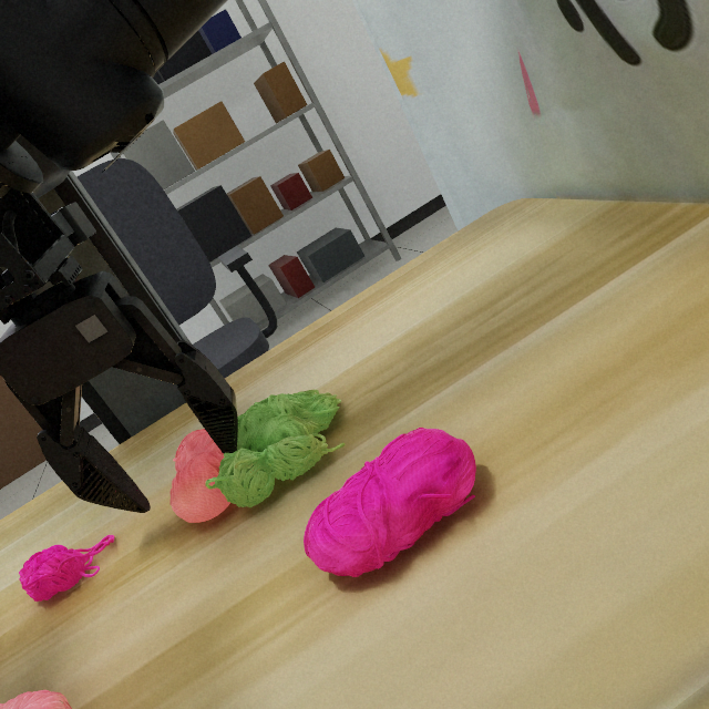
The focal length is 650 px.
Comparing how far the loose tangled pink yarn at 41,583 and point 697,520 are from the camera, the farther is the loose tangled pink yarn at 41,583.
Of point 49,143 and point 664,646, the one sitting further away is point 49,143.
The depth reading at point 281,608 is 13.6 inches.
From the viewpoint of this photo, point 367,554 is 12.5 inches away.
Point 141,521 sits 21.0 inches from the camera.
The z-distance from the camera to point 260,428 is 18.9 inches.
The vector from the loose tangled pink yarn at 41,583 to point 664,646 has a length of 17.0 inches.
